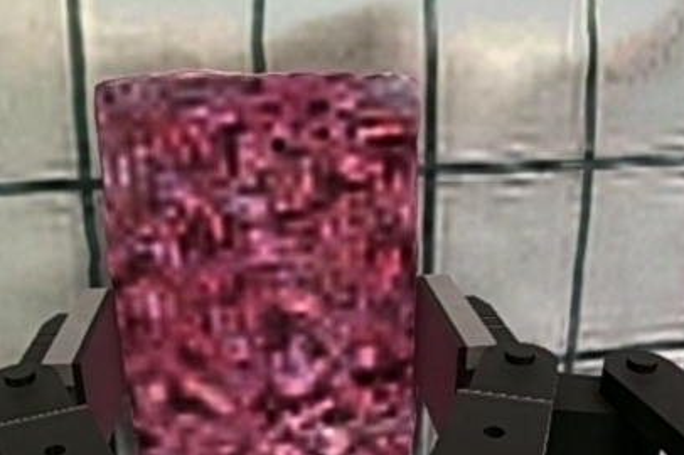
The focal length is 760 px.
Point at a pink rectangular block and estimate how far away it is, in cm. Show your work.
Location: (317, 378)
Edges: (111, 283), (419, 268)
Size in pixels = √((419 − 111)² + (283 − 268)²) = 308 px
Actual size ≈ 6.0 cm
Distance from the camera = focal length × actual size ÷ size in pixels = 760 × 6.0 ÷ 308 = 14.8 cm
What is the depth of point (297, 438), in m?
0.157
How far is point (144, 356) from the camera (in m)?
0.151
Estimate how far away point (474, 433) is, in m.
0.080
